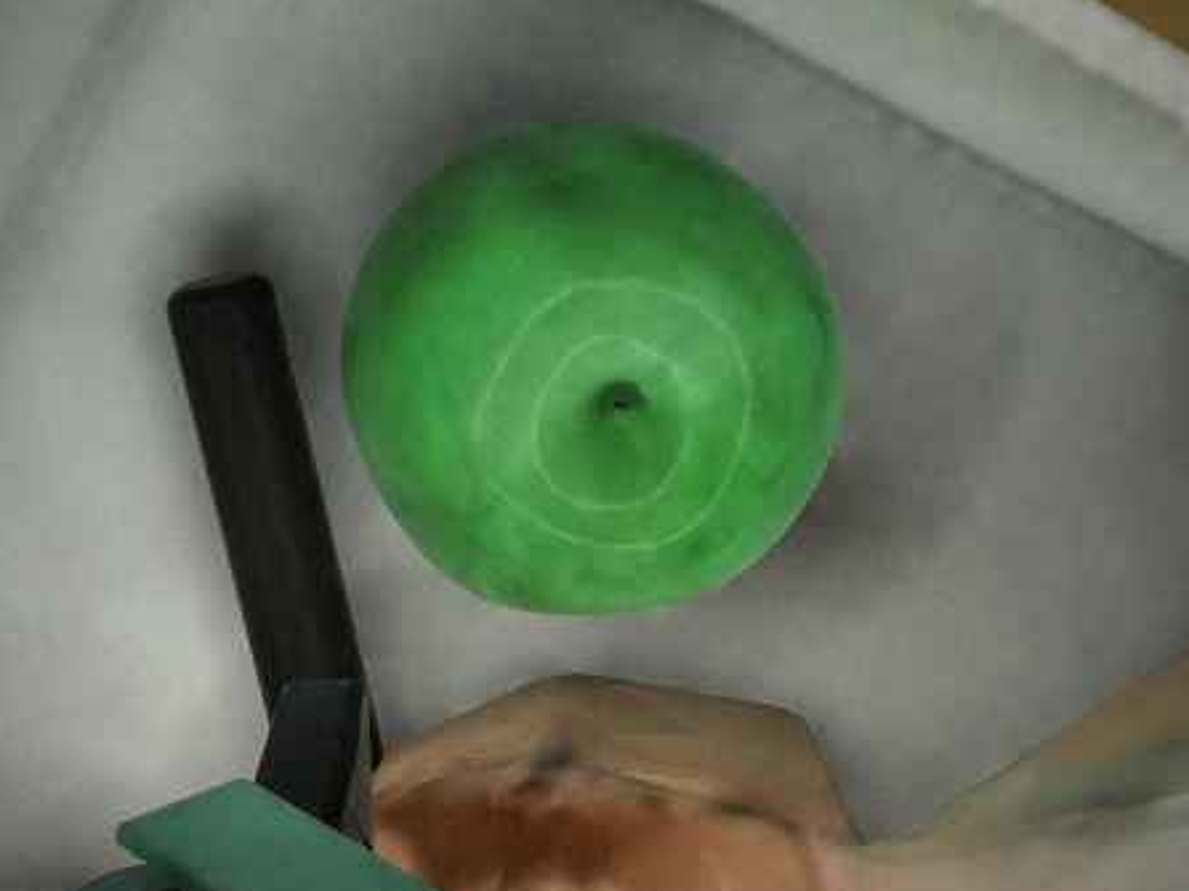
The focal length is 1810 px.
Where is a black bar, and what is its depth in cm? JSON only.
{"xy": [304, 573], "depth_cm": 31.1}
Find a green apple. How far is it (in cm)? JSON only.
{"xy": [663, 352], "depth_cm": 25.0}
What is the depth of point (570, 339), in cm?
24.7
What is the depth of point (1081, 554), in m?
0.337
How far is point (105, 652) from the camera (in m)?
0.336
